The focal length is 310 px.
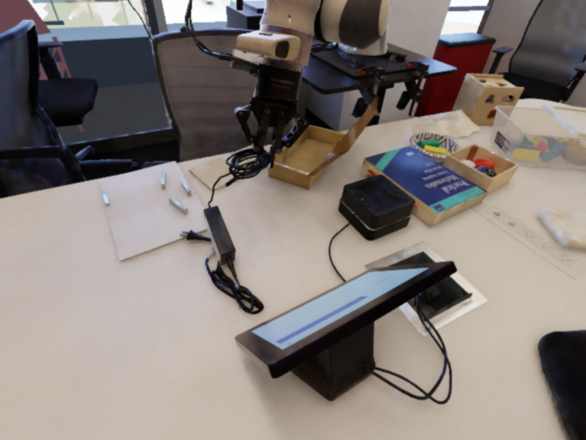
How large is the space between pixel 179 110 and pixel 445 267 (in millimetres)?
908

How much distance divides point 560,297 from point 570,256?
0.452ft

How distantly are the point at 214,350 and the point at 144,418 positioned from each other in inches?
4.57

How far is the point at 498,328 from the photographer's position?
545 millimetres

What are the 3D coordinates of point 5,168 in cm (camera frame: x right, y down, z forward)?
(-96.5, -18.1, 101.1)

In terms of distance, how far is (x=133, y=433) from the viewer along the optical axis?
0.412m

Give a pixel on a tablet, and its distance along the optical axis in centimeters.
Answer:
(336, 350), 41.1 centimeters

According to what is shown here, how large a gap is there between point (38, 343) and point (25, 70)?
3.442 feet

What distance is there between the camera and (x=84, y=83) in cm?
166.1

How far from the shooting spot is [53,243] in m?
0.623

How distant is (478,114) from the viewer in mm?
1099

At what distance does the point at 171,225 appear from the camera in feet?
2.193

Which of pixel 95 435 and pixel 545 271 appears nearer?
pixel 95 435

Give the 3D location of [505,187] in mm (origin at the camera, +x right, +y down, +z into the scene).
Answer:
(580, -97, 849)

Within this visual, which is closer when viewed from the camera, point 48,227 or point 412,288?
point 412,288

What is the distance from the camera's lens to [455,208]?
0.724 meters

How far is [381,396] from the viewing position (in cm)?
45.9

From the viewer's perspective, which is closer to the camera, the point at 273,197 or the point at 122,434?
the point at 122,434
